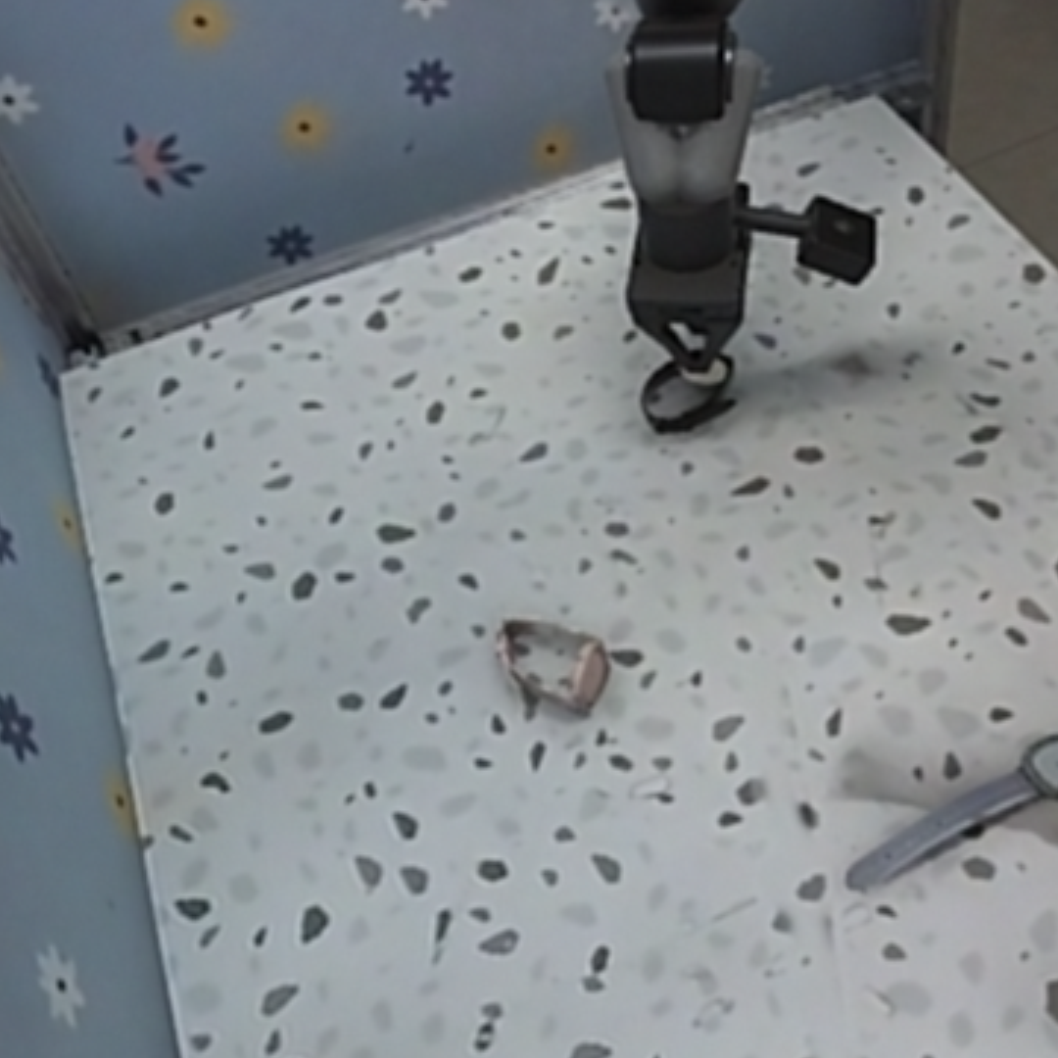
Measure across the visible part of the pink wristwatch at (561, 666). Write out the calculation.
True span ≈ 6.6 cm
Endpoints: (496, 645), (606, 681)
Apparent span = √((606 − 496)² + (681 − 645)²) = 116 px
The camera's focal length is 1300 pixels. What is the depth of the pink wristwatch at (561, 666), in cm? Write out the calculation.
Distance = focal length × true span ÷ apparent span = 1300 × 6.6 ÷ 116 = 74.0 cm
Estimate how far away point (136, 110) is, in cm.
95.2
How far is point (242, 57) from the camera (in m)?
0.95
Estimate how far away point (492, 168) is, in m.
1.10
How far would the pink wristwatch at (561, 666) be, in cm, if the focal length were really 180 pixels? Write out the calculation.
Distance = focal length × true span ÷ apparent span = 180 × 6.6 ÷ 116 = 10.2 cm
